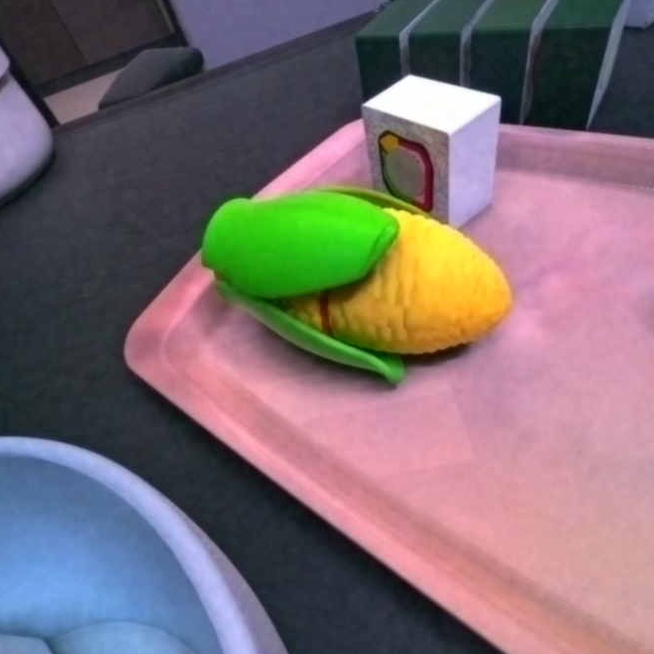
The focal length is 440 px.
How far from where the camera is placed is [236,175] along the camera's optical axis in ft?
0.696

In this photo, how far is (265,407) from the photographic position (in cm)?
12.2

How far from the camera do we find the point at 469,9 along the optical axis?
17.5 centimetres

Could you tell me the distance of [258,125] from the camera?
24.1cm

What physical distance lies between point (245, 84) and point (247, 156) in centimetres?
8.9

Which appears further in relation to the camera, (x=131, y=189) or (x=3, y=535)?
(x=131, y=189)

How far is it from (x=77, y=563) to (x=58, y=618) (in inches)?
0.65

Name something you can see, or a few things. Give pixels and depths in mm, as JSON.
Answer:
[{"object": "toy corn", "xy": [269, 240], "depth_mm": 103}, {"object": "white block", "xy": [431, 138], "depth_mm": 129}, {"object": "dark green box", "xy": [583, 46], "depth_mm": 152}]

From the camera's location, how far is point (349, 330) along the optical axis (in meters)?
0.108

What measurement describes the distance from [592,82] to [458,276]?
0.113 metres

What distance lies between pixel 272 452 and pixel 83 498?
0.041m

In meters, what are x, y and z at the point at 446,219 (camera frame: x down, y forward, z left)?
(-0.035, 0.145, -0.038)

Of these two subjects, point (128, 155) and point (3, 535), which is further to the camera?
point (128, 155)

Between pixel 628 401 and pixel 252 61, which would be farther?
pixel 252 61

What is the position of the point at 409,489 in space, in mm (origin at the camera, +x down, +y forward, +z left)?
(38, 100, -19)

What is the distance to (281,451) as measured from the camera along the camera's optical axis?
10.4 cm

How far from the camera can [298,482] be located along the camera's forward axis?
97 mm

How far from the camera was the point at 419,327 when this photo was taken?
10.1cm
